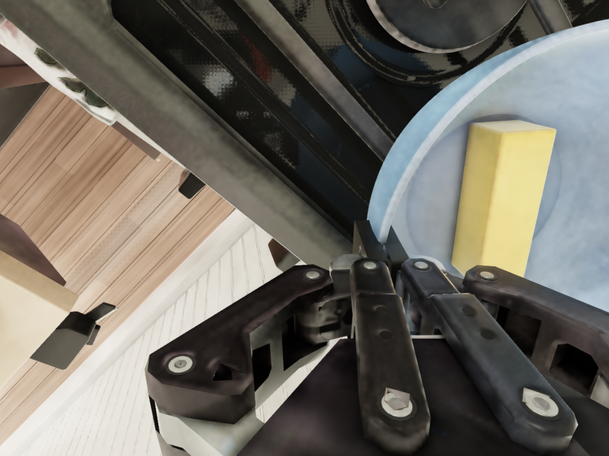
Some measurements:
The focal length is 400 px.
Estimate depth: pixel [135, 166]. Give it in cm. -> 109.4
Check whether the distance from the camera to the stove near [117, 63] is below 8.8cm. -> no
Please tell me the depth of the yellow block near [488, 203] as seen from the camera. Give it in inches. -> 7.5
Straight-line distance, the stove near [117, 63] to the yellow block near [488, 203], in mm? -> 179
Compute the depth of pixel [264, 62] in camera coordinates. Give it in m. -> 0.222
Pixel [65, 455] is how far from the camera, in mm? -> 952
